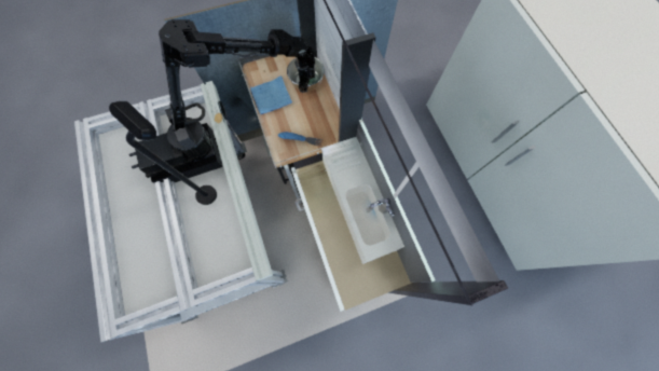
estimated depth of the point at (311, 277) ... 127.7 cm
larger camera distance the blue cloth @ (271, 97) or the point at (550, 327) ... the point at (550, 327)
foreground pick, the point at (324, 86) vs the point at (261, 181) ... the point at (324, 86)
